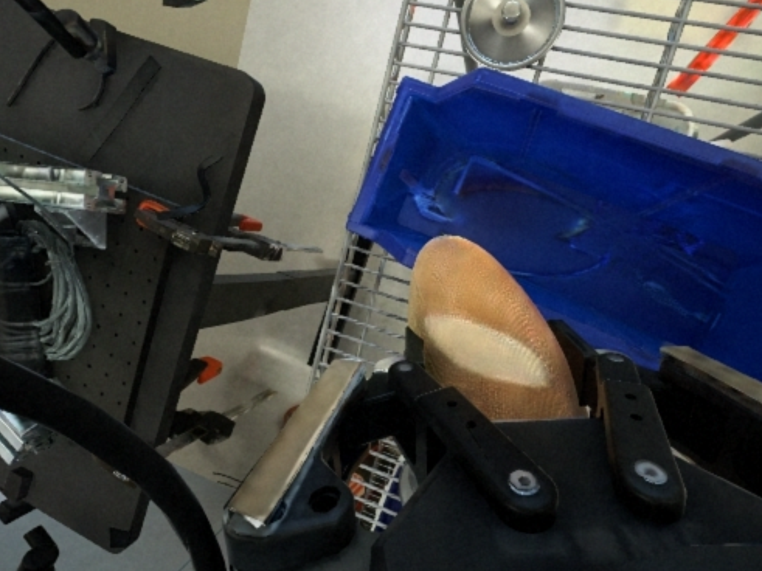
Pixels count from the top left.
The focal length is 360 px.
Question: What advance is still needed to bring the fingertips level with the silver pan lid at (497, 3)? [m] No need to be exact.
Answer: I'd say 0.25 meters.

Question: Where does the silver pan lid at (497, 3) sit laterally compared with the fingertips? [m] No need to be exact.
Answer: 0.05 meters to the right, approximately.

